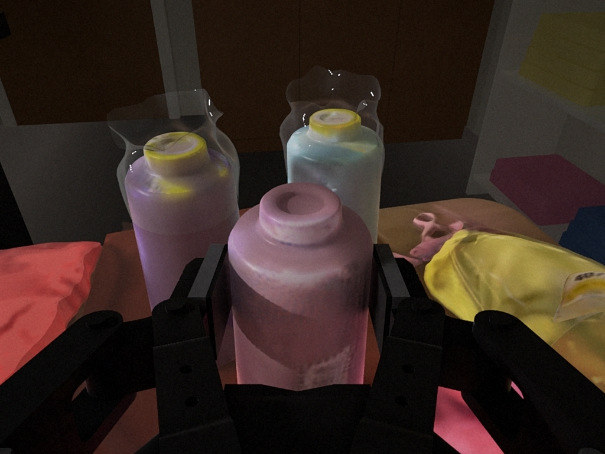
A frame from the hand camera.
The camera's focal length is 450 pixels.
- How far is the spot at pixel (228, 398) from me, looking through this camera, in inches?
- 3.6 inches
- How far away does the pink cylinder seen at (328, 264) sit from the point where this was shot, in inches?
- 5.3 inches
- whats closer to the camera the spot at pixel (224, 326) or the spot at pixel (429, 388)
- the spot at pixel (429, 388)
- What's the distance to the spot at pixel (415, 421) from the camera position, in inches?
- 3.1 inches
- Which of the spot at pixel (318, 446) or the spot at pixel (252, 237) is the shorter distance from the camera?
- the spot at pixel (318, 446)
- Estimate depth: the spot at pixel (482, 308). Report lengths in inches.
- 10.3 inches
